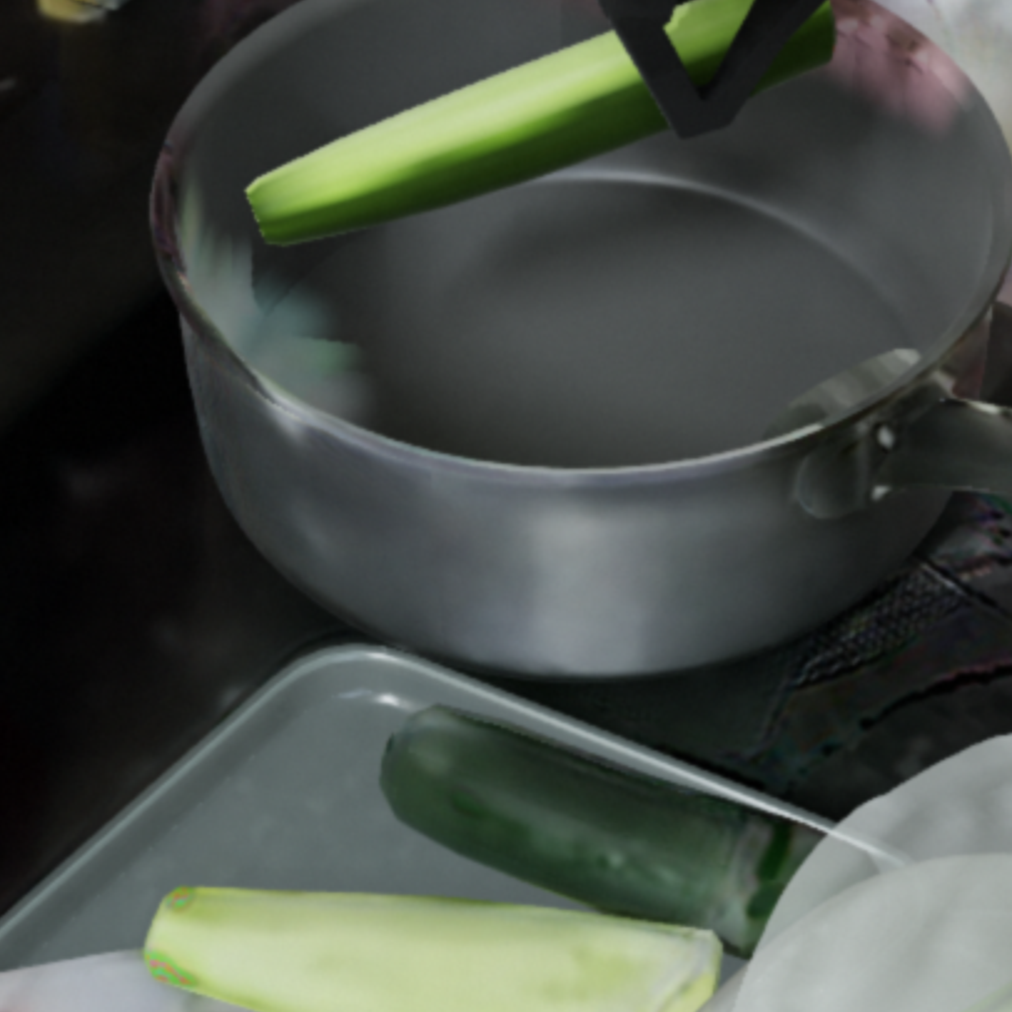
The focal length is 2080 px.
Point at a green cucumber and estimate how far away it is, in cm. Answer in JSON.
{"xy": [512, 120], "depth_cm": 50.7}
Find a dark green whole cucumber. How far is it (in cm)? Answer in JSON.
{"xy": [452, 763], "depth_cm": 47.8}
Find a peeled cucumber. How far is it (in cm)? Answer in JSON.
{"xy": [420, 995], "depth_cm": 45.0}
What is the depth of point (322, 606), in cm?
54.4
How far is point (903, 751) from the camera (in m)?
0.518
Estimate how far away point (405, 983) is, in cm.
45.2
